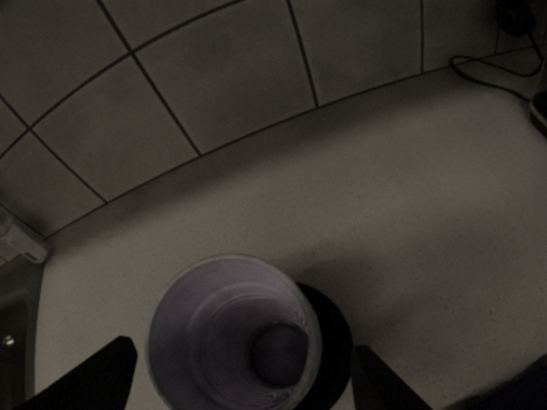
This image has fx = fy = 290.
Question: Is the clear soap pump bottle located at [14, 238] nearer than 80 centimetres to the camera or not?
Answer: yes

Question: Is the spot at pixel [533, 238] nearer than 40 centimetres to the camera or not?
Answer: yes

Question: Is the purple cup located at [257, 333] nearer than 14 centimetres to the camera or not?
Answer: no

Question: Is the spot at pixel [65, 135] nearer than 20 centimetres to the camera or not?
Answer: no

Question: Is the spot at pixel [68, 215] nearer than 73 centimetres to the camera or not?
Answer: yes

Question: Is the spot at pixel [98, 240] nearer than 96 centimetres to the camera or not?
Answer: yes

